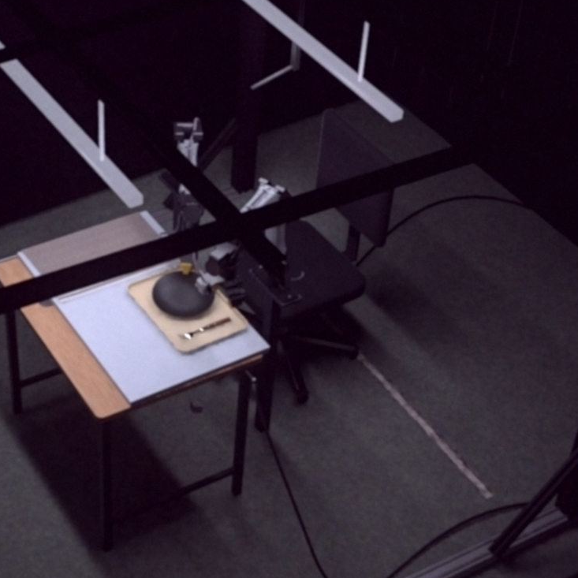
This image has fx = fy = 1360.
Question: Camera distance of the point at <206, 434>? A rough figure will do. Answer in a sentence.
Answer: From the viewpoint of this photo, the point at <206, 434> is 503 centimetres away.

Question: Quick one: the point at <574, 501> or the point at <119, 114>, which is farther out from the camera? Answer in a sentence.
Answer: Of the point at <119, 114> and the point at <574, 501>, the camera is farther from the point at <574, 501>.

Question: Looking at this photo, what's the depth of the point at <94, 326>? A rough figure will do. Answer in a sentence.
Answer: The point at <94, 326> sits 439 centimetres from the camera.

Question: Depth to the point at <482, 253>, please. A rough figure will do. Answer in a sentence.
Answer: From where the picture was taken, the point at <482, 253> is about 597 centimetres away.

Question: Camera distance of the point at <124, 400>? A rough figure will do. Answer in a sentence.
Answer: The picture puts the point at <124, 400> at a depth of 418 centimetres.

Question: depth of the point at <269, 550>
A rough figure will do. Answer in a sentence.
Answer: The estimated depth of the point at <269, 550> from the camera is 464 centimetres.

